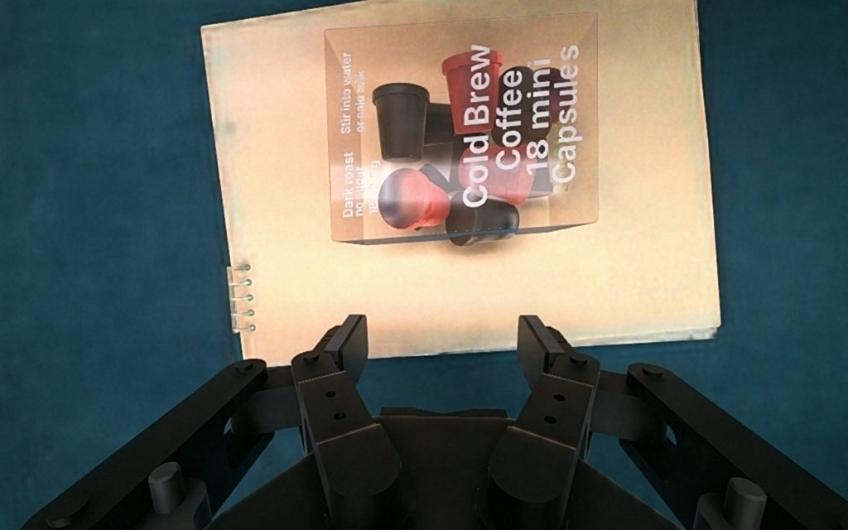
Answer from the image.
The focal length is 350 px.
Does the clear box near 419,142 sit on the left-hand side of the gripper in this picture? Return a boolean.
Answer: True
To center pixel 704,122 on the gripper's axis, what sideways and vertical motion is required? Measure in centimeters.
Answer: Right 15.3 centimeters, up 9.9 centimeters.
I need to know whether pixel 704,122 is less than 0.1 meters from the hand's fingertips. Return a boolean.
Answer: False
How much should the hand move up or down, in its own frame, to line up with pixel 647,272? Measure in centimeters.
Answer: Up 1.3 centimeters.
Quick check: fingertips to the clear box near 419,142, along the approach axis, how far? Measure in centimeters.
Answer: Approx. 1.2 centimeters.
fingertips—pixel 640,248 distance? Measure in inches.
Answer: Approx. 5.5 inches.
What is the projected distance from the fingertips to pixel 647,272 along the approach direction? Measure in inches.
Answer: Approx. 2.6 inches.
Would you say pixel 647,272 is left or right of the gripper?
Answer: Right.
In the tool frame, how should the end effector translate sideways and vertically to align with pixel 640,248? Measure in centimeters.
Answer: Right 11.8 centimeters, up 2.7 centimeters.
